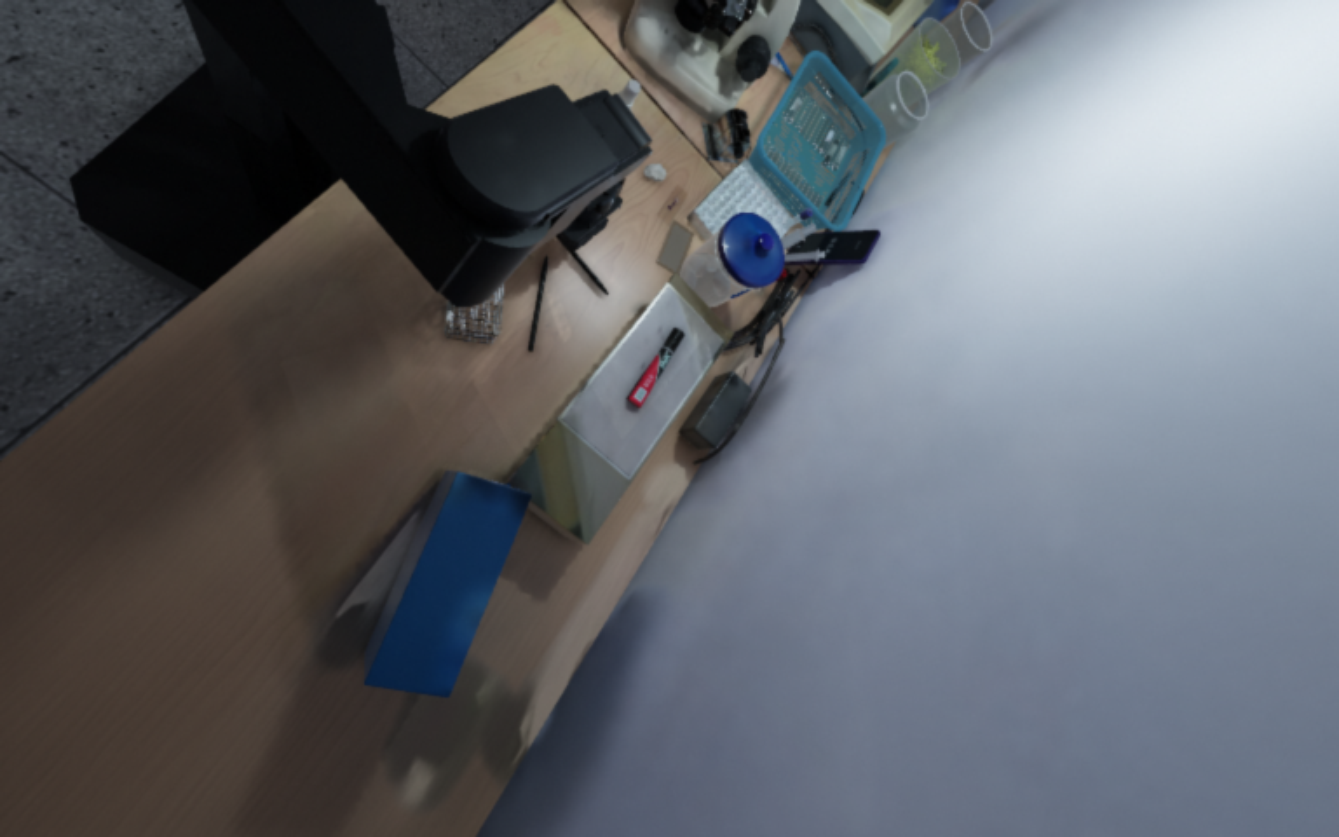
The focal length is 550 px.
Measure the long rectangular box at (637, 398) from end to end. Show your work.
Physical size ≈ 39.5 cm
Edges: (542, 519), (710, 308)
Size in pixels = √((710 - 542)² + (519 - 308)²) = 270 px
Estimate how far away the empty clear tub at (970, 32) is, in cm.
112.2
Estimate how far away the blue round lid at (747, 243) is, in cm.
80.0
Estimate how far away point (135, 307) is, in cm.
132.2
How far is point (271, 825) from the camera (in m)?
0.584
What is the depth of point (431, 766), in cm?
66.1
